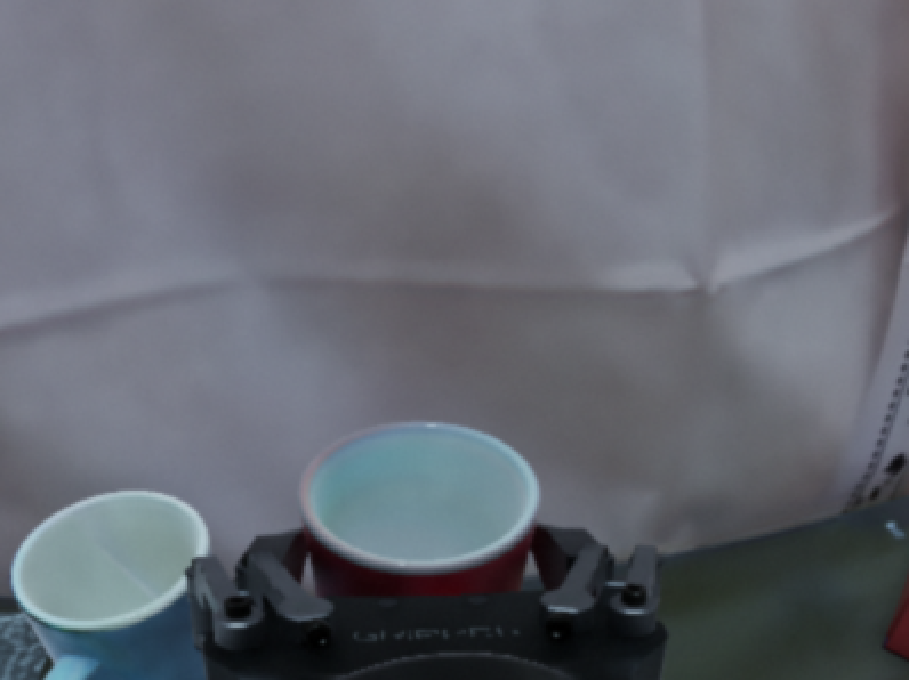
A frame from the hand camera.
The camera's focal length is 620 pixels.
Left/right offset of the light blue mug @ (122, 576) with respect to the end effector? Reply in plain English.

That's 133 mm to the left.

My hand camera: how far up or down to the light blue mug @ (122, 576) from my aim? Reply in plain English.

38 mm down in the wrist view.

Along the line the hand is pointing, how far ahead of the fingertips does the light blue mug @ (122, 576) lie? Reply in plain English.

27 mm.

